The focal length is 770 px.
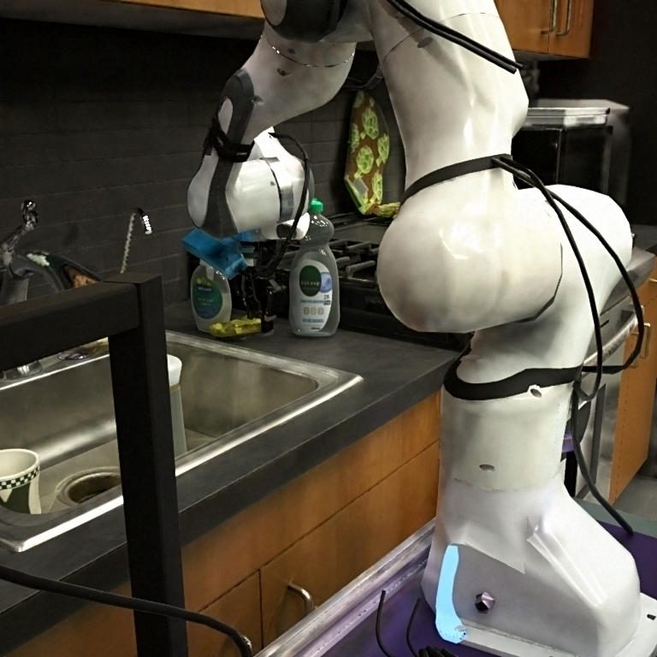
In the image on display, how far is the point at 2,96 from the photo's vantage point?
117.1 centimetres

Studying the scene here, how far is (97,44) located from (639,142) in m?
1.75

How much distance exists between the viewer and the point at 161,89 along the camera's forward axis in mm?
1417

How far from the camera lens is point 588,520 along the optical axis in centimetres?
69.3

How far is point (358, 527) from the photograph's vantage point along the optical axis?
108.0cm

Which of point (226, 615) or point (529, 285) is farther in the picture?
point (226, 615)

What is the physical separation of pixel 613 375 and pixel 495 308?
51.37 inches

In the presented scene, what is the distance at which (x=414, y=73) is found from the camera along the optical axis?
63.6 centimetres

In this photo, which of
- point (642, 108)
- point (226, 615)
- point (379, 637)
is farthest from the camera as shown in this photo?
point (642, 108)

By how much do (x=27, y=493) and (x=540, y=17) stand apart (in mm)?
1747

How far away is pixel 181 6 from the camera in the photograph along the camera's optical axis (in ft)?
3.43

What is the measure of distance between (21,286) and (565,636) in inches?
31.20

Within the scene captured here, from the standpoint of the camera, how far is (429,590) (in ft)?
2.38

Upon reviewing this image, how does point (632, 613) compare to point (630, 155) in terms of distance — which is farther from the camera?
point (630, 155)

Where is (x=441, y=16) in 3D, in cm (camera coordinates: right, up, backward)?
(9.3, 25.5, -62.7)

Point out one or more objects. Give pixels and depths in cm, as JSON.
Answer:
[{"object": "soap bottle", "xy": [318, 269], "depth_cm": 125.9}, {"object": "yellow sponge", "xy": [235, 328], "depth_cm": 125.9}]

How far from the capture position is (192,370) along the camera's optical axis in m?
1.25

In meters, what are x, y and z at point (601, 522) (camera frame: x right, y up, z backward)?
(0.309, -0.219, -0.867)
